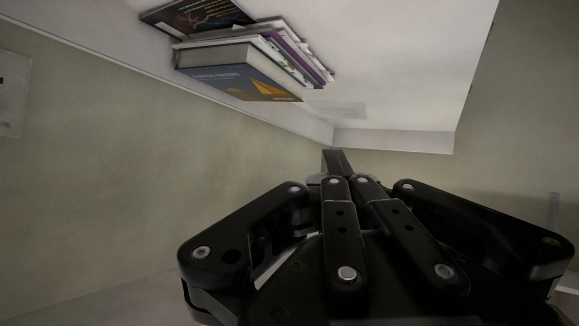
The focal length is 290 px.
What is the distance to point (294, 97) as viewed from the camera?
693mm

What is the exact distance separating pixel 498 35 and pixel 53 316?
174.1 centimetres

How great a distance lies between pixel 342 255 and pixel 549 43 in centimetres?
163.3

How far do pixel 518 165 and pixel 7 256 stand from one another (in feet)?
5.236

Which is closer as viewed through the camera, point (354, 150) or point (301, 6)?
point (301, 6)

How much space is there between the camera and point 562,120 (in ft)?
3.812

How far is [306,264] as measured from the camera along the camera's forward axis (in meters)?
0.088

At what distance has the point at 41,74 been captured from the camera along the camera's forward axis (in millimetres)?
437

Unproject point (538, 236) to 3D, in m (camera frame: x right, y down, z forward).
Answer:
(0.081, 0.024, 0.094)

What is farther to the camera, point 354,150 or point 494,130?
point 354,150

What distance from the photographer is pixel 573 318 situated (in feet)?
3.219

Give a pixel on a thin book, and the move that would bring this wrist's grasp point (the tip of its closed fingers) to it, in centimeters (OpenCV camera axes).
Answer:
(255, 37), offset (-8.3, -21.9, 32.9)

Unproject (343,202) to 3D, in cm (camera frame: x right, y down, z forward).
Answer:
(2.0, 1.4, 10.5)

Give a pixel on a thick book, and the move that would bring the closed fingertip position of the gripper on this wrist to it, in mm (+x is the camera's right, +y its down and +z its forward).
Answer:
(254, 83), offset (-100, -173, 455)

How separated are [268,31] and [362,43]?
18.9 cm

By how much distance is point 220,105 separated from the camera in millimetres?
793

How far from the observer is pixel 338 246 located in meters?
0.084

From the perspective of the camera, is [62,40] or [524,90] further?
[524,90]

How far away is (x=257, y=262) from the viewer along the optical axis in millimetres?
111
